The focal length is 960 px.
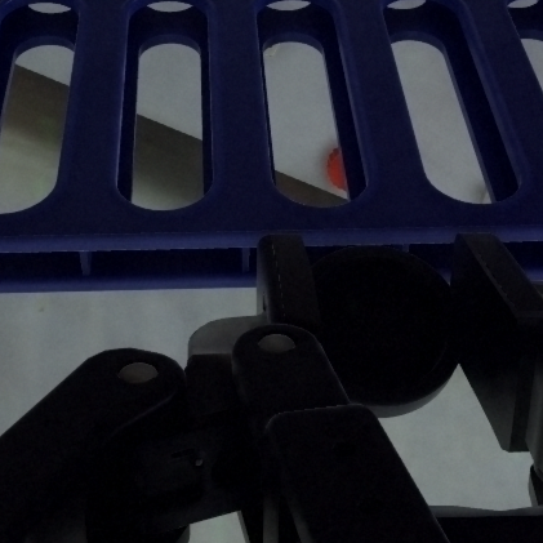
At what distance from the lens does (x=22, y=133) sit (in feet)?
1.649

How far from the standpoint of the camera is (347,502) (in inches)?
3.57

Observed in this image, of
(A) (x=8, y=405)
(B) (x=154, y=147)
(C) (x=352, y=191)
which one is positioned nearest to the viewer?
(C) (x=352, y=191)

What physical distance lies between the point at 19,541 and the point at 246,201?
0.124m

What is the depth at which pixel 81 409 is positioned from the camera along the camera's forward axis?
0.112 metres

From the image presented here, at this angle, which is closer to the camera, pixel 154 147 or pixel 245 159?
pixel 245 159

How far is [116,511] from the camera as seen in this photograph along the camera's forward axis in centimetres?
12.3

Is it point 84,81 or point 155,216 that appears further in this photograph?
point 84,81

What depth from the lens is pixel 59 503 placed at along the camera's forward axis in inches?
3.93

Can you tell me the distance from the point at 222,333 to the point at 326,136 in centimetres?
37.0

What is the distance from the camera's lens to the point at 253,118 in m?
0.228

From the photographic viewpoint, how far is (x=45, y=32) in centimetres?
27.1

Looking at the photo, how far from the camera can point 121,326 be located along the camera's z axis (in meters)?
0.460

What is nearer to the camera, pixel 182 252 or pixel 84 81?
pixel 182 252

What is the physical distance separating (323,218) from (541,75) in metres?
0.313

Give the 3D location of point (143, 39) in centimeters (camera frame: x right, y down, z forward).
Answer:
(-3.6, -6.6, 27.0)

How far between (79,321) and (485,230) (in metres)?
0.279

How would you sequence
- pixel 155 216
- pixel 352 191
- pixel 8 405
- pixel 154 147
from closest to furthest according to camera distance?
pixel 155 216 → pixel 352 191 → pixel 8 405 → pixel 154 147

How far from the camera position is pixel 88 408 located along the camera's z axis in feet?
0.369

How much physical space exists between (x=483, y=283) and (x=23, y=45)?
0.167 m

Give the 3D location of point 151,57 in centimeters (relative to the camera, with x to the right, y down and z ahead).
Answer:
(-5.8, -10.3, 45.7)

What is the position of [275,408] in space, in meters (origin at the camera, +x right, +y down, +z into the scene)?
(0.000, 0.016, 0.111)
